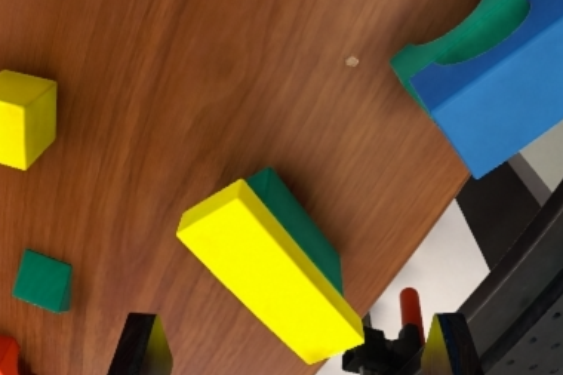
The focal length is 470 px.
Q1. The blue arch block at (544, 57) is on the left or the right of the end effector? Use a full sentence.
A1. To line up with the blue arch block at (544, 57), the gripper must shift right.

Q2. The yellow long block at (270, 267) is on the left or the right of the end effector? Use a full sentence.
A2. To line up with the yellow long block at (270, 267), the gripper must shift left.

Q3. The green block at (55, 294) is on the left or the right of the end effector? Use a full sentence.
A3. To line up with the green block at (55, 294), the gripper must shift left.

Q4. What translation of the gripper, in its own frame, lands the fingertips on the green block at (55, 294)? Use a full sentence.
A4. The hand-frame displacement from the fingertips to the green block at (55, 294) is 13.0 centimeters to the left, 7.5 centimeters down and 7.7 centimeters forward.

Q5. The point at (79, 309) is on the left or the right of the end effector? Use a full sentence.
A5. To line up with the point at (79, 309), the gripper must shift left.

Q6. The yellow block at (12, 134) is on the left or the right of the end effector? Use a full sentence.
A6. To line up with the yellow block at (12, 134), the gripper must shift left.

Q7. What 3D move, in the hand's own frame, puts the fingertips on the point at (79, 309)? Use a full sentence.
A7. The hand-frame displacement from the fingertips to the point at (79, 309) is 12.9 centimeters to the left, 10.1 centimeters down and 9.1 centimeters forward.

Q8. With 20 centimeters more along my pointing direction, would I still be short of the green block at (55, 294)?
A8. no

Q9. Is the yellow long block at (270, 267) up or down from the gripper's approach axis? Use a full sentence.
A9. In the gripper frame, the vertical direction toward the yellow long block at (270, 267) is down.

